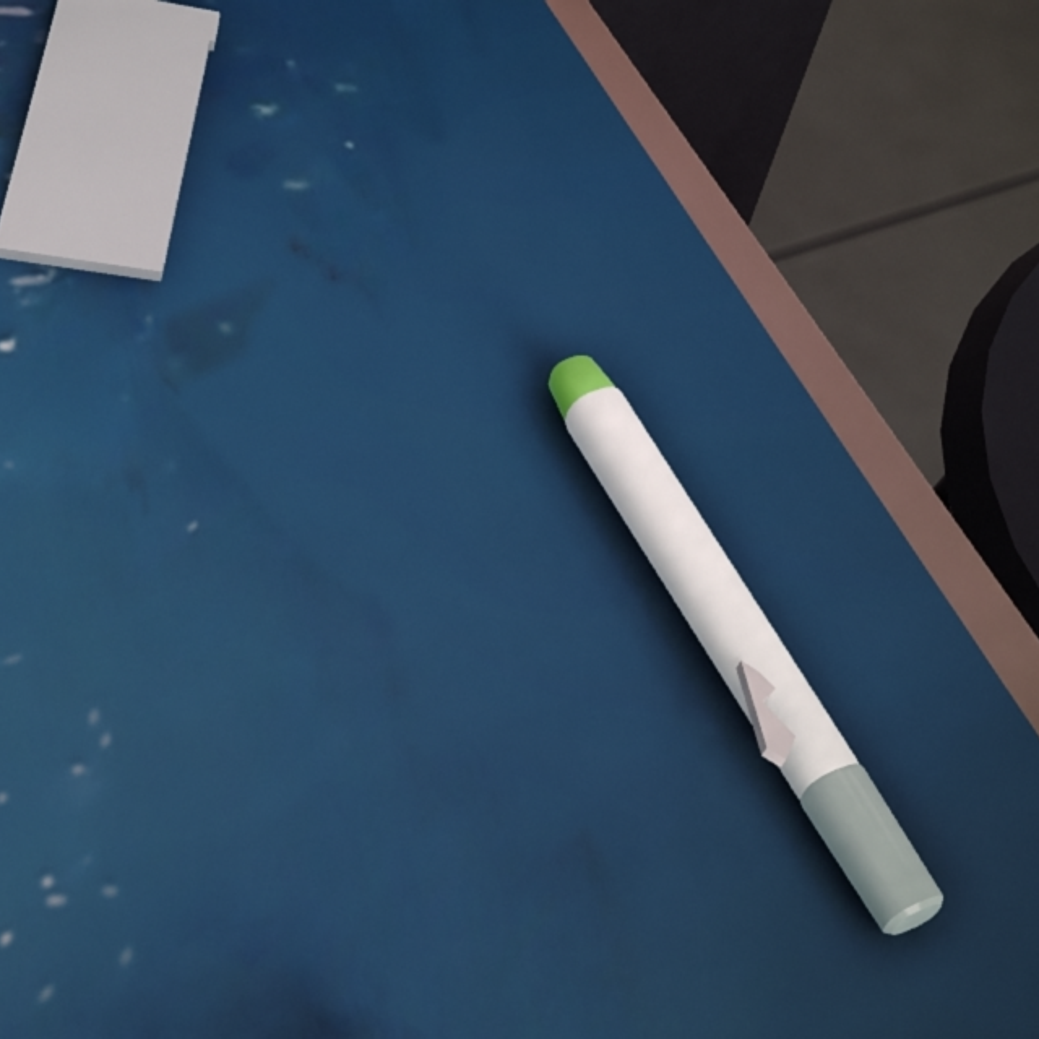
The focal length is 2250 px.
**Question:** Before I do anything, I need to know how wide the white marker is. In cm, please. Leave out the unit.
**Answer:** 1.2

**Question:** How far does the white marker extend at its longest in cm? Leave out the unit.
**Answer:** 12.3

